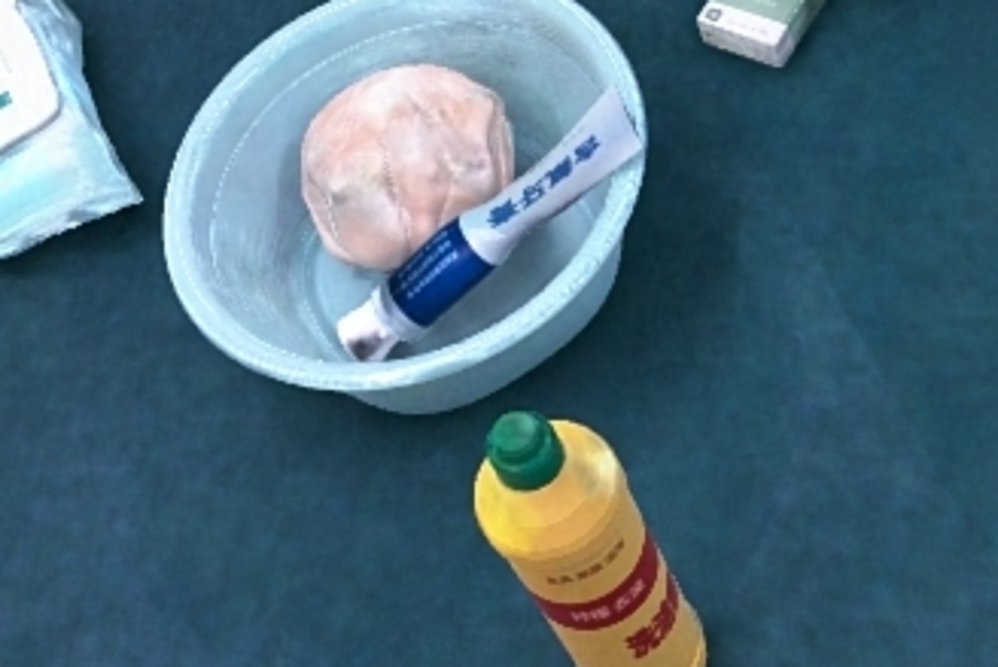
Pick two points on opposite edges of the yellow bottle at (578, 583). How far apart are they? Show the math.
Real size ≈ 5.8 cm
Edge pixels: (538, 608), (653, 540)
Size in the image = √((653 − 538)² + (608 − 540)²) = 134 px
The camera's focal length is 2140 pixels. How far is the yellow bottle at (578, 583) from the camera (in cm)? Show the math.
Distance = focal length × real size / size in the image = 2140 × 5.8 / 134 = 92.6 cm
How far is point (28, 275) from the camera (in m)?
1.254
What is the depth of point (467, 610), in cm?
108.4
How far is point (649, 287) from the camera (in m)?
1.152
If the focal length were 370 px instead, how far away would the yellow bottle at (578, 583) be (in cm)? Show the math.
Distance = focal length × real size / size in the image = 370 × 5.8 / 134 = 16.0 cm
